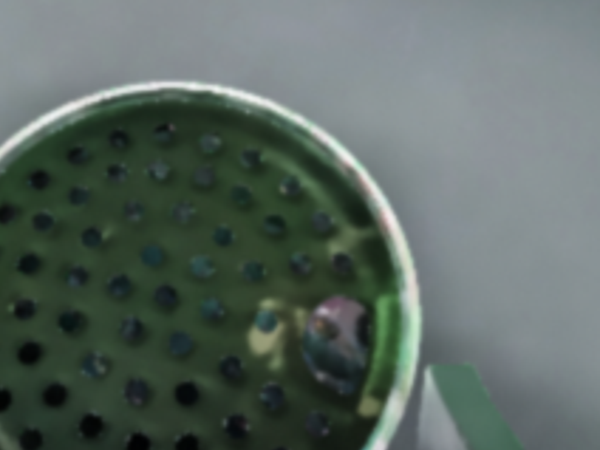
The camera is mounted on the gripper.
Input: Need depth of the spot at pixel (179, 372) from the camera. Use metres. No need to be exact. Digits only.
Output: 0.13
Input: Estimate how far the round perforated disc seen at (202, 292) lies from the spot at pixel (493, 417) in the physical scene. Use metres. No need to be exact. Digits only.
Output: 0.05
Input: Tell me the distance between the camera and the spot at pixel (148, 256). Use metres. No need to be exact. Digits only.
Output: 0.15
